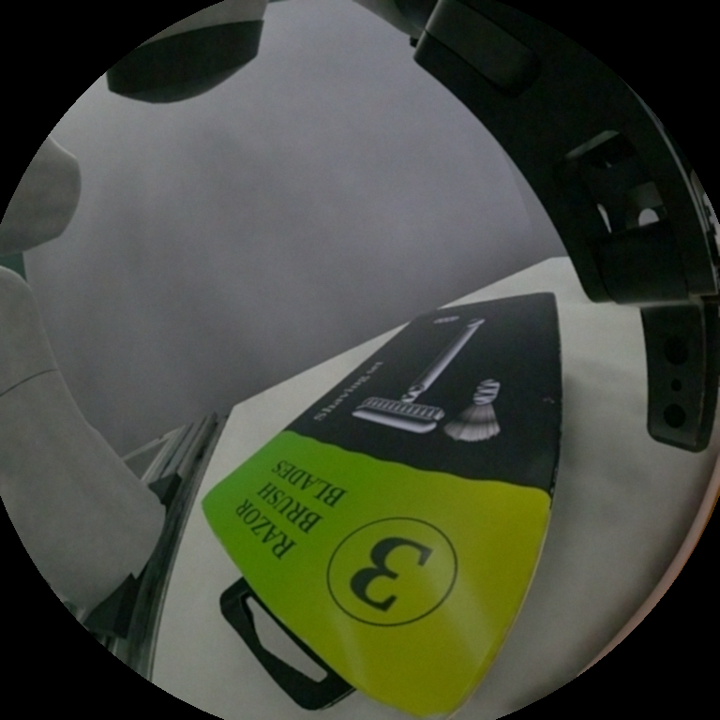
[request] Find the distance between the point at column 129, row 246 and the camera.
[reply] That's 29.0 cm.
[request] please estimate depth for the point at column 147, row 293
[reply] It's roughly 31.9 cm from the lens.
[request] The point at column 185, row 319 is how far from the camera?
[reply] 34.7 cm.
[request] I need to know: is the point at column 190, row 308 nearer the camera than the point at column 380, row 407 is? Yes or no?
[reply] no
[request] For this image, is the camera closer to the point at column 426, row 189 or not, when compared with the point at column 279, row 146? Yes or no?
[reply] no
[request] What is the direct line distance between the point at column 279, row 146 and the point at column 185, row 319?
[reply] Around 32.0 cm.
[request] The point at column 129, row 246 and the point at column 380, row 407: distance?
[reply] Straight line: 47.9 cm.
